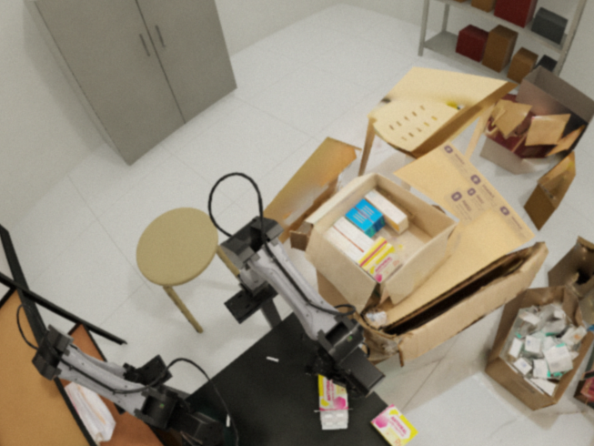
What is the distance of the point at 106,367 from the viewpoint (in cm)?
69.6

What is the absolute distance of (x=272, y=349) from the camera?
0.928 m

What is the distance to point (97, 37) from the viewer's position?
139.3 cm

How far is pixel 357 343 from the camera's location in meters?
0.587

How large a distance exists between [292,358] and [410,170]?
67.3cm

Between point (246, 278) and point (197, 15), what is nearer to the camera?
point (246, 278)

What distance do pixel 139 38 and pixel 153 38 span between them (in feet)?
0.272

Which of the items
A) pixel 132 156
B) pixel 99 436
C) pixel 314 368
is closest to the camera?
pixel 314 368

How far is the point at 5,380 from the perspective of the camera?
68.9cm

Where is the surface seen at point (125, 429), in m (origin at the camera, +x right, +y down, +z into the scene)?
(-0.558, 0.654, 0.914)

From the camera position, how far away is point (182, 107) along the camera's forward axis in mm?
2056

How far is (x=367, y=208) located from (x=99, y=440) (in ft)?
3.650

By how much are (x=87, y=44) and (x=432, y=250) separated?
1739 millimetres

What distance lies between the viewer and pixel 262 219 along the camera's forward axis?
1.880 feet

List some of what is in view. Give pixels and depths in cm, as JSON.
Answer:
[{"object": "open carton", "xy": [565, 116], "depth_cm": 140.4}, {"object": "shelf rack", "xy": [32, 408], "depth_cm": 63.9}, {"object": "brown cardboard box", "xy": [497, 371], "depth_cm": 109.6}, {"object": "beige chair", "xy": [419, 96], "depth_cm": 143.4}]

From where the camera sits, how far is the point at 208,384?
884mm

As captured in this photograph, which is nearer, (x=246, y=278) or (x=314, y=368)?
(x=314, y=368)

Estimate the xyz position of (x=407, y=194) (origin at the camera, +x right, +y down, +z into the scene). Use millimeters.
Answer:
(318, -86, 994)
